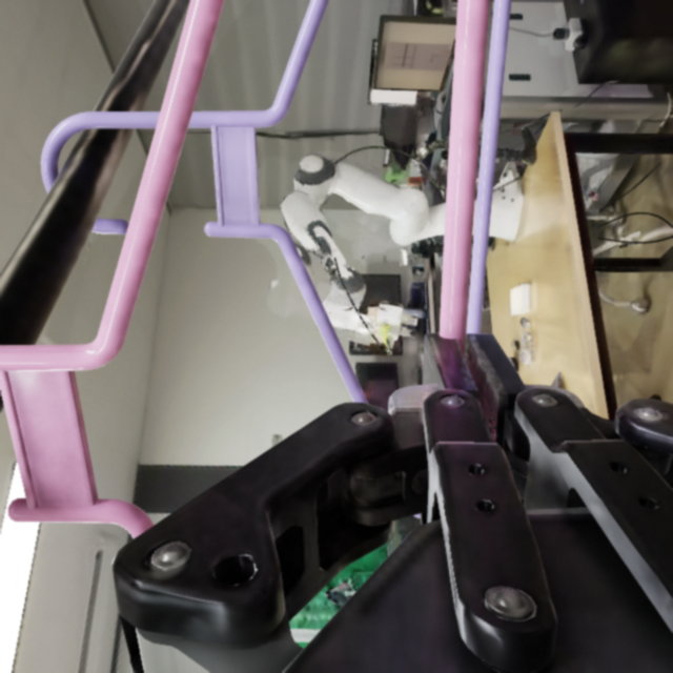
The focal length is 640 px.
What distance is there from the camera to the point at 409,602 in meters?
0.084

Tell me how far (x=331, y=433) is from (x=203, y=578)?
0.131 ft

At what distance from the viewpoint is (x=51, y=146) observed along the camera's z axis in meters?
0.279

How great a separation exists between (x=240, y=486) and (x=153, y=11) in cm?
40.4

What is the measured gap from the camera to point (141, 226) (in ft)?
0.504

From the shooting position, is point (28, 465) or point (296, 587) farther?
point (28, 465)

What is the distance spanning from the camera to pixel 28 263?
22.4 cm

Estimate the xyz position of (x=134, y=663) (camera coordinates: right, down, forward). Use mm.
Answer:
(-30, 49, 96)

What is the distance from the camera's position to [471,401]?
12.9cm

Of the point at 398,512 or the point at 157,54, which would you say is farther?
the point at 157,54

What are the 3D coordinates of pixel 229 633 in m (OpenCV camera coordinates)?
(-0.014, 0.039, 0.084)

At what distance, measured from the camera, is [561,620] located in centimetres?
8.0

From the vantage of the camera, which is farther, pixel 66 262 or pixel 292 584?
pixel 66 262

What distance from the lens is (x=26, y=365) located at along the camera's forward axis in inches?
6.56

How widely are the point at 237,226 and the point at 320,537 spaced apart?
0.644 ft

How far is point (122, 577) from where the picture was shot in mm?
87

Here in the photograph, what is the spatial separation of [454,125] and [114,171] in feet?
0.640
